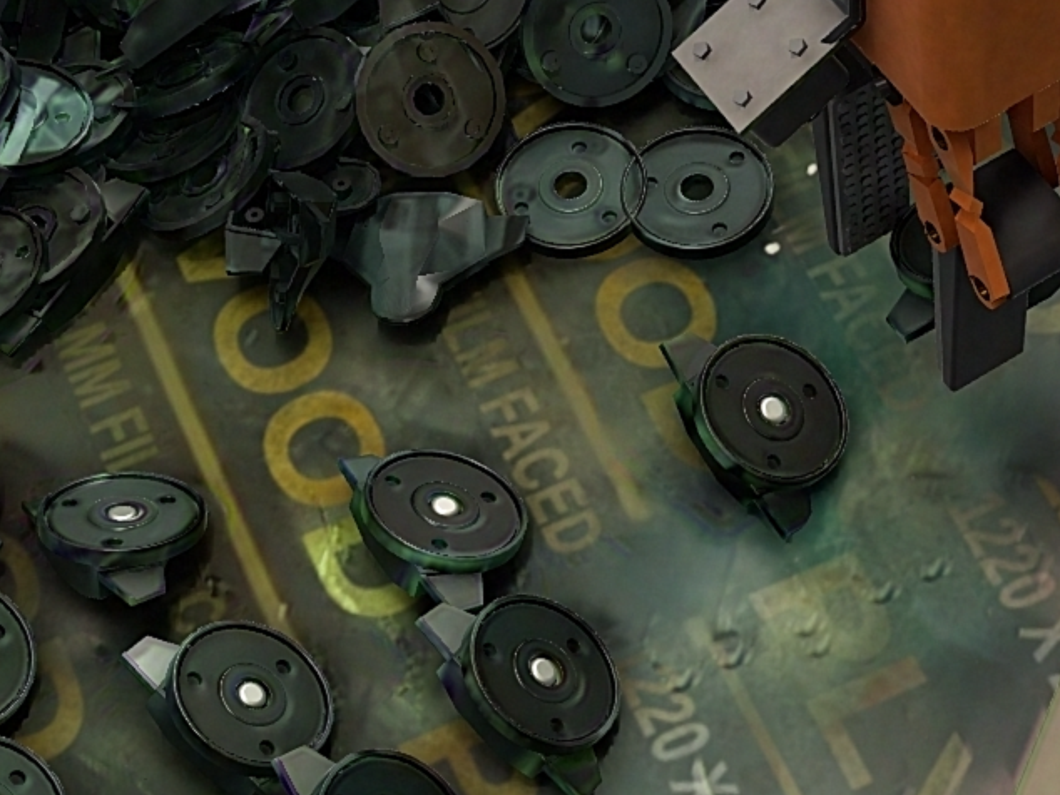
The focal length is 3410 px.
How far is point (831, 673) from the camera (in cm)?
87.3
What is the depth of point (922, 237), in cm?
84.0
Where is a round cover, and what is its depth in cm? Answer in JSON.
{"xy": [582, 159], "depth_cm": 96.9}
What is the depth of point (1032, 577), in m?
0.884
